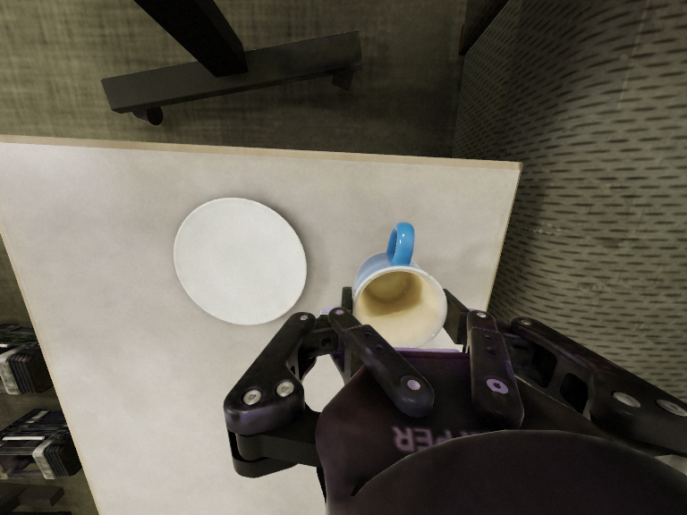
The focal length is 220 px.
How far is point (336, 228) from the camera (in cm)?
23.5
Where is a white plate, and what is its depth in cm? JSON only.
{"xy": [252, 247], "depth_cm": 23.6}
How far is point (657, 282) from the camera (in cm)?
24.2
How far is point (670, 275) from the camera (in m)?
0.24
